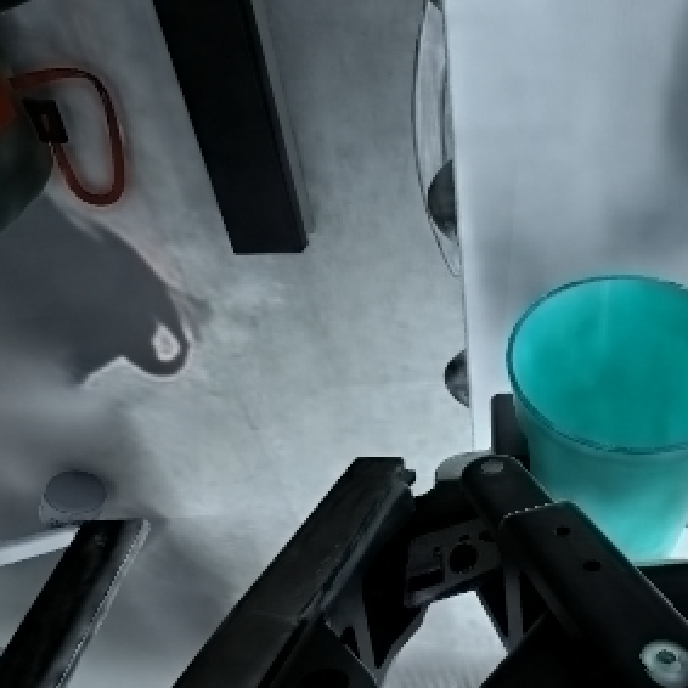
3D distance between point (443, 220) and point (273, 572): 150 millimeters
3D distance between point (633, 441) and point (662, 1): 106 millimeters
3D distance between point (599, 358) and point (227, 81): 511 millimeters
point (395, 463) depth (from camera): 120 millimeters
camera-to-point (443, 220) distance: 221 millimeters
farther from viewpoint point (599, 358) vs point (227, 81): point (227, 81)
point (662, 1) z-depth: 140 millimeters
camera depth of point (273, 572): 96 millimeters
